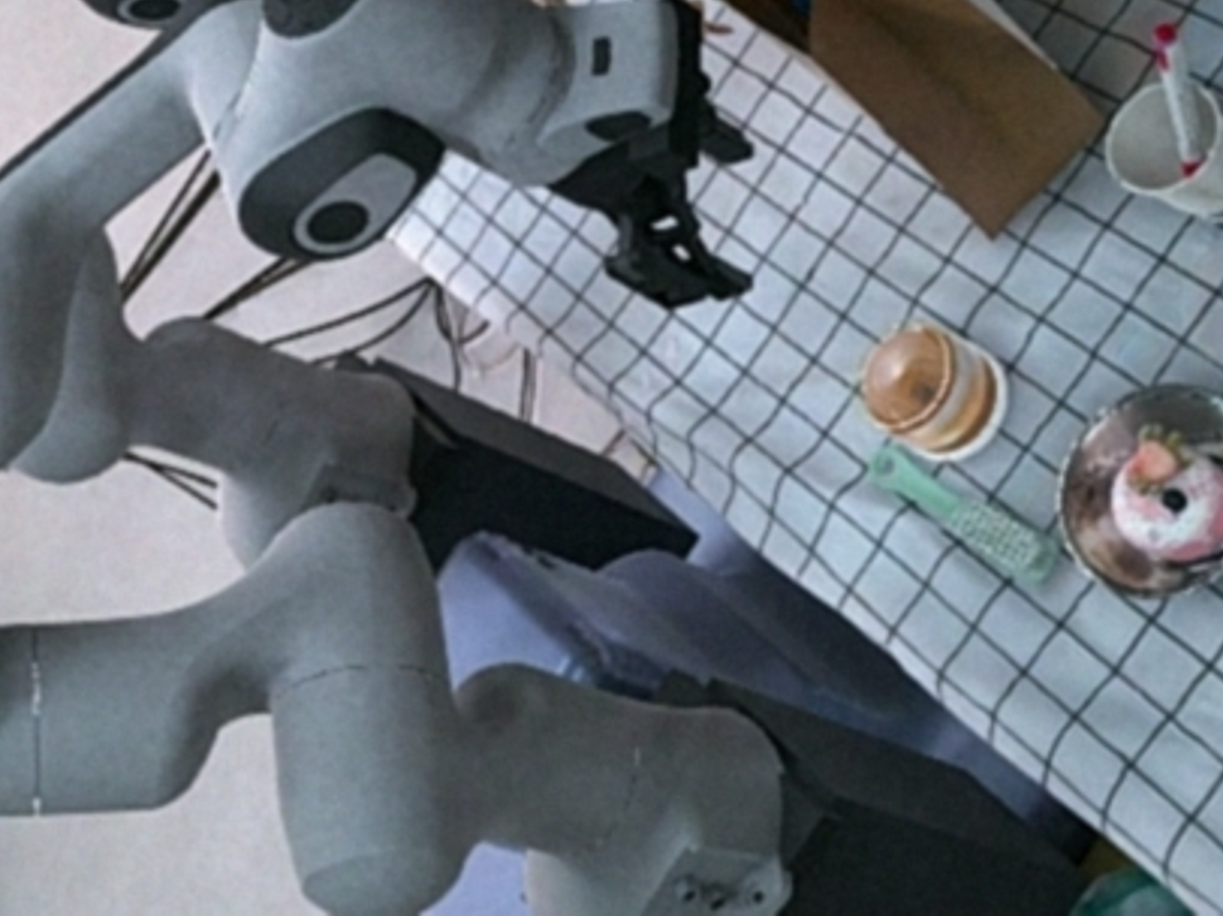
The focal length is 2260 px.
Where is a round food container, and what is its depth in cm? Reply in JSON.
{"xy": [893, 369], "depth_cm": 151.6}
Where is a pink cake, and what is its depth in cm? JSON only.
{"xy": [1158, 498], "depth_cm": 136.3}
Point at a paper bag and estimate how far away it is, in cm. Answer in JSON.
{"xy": [998, 106], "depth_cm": 152.5}
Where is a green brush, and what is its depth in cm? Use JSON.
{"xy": [1028, 558], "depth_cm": 144.4}
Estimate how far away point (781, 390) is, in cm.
165.6
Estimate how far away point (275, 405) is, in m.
1.820
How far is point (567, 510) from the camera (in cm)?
200.0
